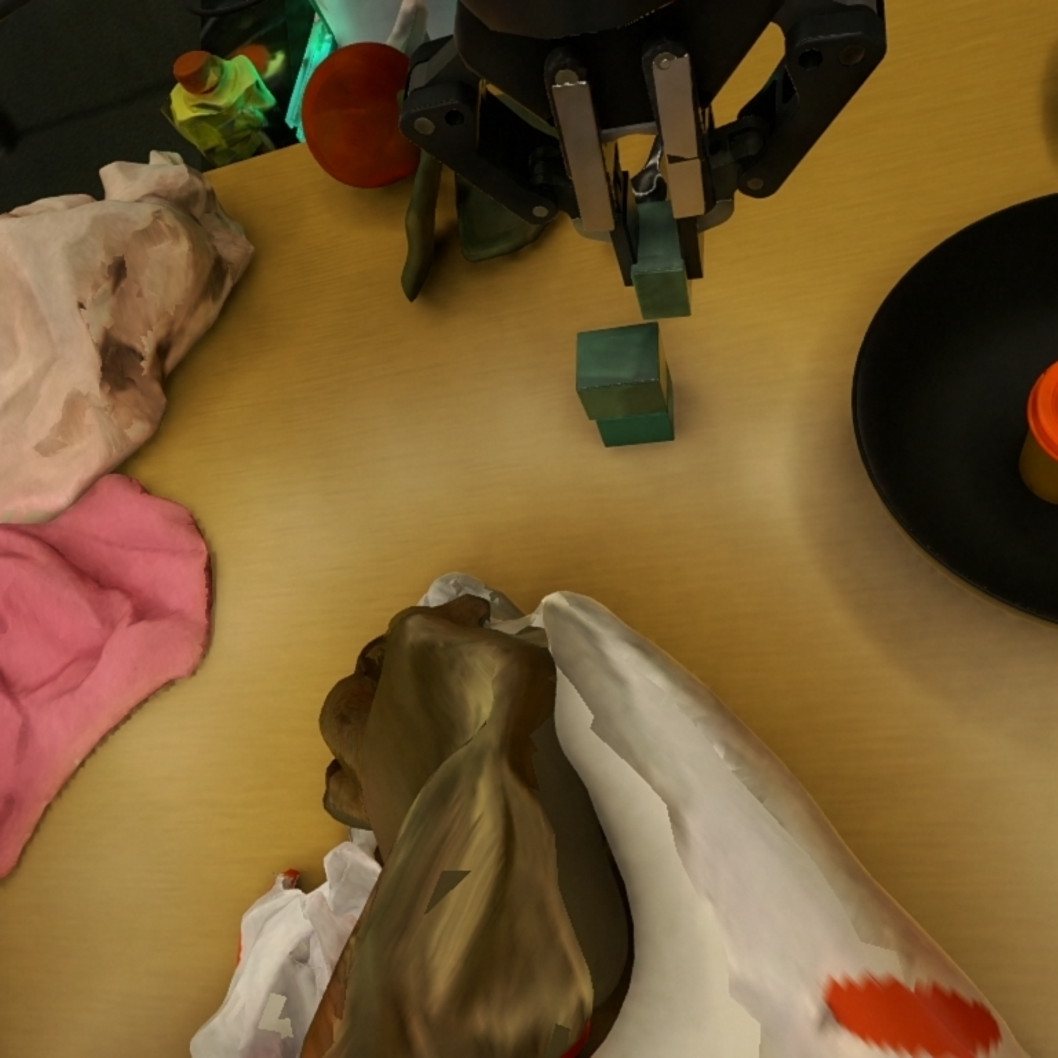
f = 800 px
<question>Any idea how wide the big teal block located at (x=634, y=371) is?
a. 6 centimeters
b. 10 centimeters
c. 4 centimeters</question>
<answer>c.</answer>
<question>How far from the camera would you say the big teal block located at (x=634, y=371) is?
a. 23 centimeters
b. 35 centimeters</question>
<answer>b.</answer>
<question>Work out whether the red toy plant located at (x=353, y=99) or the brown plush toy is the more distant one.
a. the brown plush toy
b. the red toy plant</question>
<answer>b.</answer>
